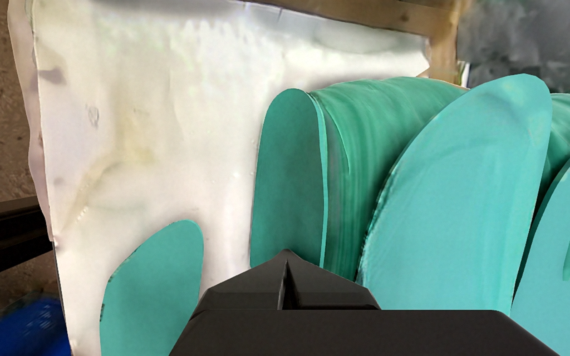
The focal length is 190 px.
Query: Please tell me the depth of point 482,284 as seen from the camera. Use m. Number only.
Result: 0.088
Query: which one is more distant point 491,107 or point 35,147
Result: point 35,147
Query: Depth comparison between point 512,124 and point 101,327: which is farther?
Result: point 101,327
